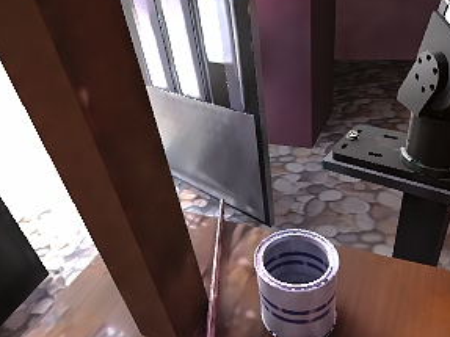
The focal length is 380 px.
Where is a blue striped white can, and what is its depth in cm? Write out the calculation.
Position in the image: (300, 289)
Edges: (258, 287), (336, 287)
Size in the image = 336 - 258 = 78 px
Real size: about 5.1 cm
Distance = focal length * real size / size in the image = 380 * 5.1 / 78 = 24.8 cm
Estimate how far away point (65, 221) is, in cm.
164.3
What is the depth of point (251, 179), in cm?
123.3
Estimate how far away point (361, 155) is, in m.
0.410
